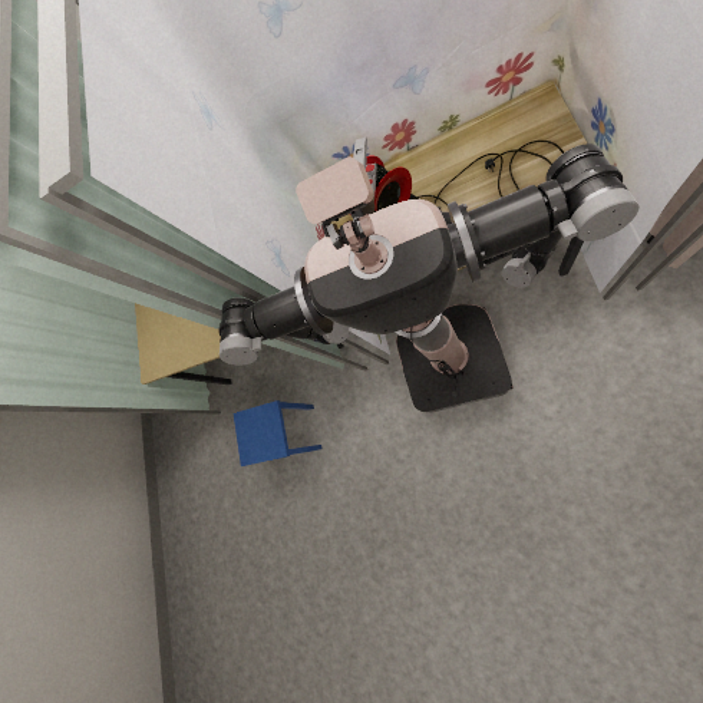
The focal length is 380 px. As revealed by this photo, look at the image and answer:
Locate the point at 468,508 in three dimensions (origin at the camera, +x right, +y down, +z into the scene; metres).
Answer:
(0.607, 0.833, 2.067)

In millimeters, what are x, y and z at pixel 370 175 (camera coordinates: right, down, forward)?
(60, -612, 1327)

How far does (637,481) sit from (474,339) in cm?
96.4

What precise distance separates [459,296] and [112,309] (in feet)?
6.50

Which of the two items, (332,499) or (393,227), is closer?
(393,227)

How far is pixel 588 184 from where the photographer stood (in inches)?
27.09

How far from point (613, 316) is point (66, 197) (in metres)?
2.25

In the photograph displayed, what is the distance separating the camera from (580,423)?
1963mm

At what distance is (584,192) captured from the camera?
2.262 feet

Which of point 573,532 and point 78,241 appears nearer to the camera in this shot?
point 78,241

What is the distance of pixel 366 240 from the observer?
0.66 meters

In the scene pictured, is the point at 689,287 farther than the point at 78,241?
Yes

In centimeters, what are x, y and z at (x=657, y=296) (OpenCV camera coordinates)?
(145.7, -26.5, 194.3)

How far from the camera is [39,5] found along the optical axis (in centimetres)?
62.6

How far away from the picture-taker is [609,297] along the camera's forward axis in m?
1.98

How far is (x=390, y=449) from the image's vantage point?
225.3 centimetres

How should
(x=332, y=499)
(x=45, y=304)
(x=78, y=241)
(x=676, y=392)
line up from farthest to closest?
(x=332, y=499)
(x=676, y=392)
(x=45, y=304)
(x=78, y=241)

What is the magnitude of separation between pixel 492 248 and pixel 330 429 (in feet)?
6.03

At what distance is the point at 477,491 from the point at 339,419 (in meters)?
0.87

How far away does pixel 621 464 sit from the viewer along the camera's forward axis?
6.178 ft

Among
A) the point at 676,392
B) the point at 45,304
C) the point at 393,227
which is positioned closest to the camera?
the point at 393,227

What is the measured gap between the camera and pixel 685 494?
1792 mm

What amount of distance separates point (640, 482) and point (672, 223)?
1.21 m
